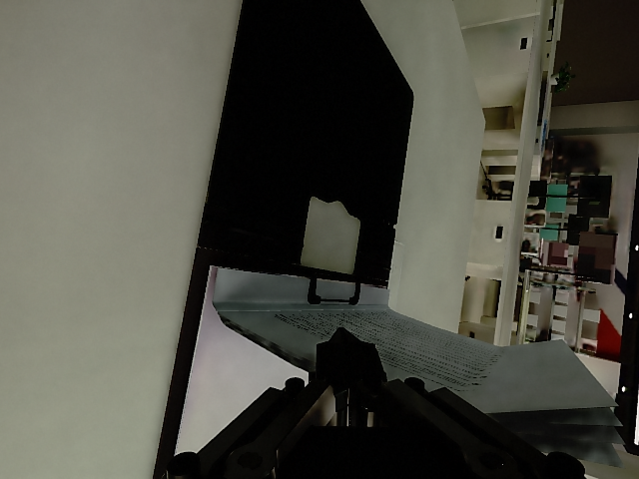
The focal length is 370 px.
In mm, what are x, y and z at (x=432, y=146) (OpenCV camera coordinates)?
(191, -158, 622)

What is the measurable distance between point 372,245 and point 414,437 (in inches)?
13.44

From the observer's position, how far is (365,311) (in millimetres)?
383

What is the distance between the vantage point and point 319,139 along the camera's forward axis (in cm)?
31.4

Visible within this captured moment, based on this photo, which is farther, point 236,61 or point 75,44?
point 236,61

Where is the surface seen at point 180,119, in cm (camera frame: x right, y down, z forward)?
(-7.5, -6.5, 19.8)

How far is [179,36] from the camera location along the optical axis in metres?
0.193

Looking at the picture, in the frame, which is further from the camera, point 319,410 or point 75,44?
point 75,44

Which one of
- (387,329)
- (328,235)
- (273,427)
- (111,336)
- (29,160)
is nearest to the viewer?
(273,427)

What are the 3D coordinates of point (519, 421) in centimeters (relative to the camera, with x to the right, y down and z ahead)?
(7.1, 6.5, 13.1)

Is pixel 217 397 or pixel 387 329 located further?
pixel 387 329

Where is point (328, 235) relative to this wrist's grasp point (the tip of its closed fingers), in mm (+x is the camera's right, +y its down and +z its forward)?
(-2, -51, 156)

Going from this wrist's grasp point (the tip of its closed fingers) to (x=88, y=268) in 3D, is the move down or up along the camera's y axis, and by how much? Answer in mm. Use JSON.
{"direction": "up", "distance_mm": 33}

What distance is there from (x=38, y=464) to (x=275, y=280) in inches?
6.00

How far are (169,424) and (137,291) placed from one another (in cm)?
8.0

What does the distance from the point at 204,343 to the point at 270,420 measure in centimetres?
13.2

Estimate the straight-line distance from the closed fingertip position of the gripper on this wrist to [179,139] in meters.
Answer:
0.133

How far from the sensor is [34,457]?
0.153 m

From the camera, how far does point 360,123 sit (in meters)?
0.378

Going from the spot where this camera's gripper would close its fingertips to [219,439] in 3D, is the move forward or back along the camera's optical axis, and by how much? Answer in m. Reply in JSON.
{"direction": "back", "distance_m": 0.106}

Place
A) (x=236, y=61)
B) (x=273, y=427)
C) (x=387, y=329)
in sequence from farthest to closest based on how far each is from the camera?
(x=387, y=329) > (x=236, y=61) > (x=273, y=427)

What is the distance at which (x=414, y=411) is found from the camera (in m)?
0.097

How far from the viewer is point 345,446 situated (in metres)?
0.092

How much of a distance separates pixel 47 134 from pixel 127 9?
0.071 meters

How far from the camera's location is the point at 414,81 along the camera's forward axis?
0.516 meters

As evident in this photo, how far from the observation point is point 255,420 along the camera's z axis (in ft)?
0.302

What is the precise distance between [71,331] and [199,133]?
11.9cm
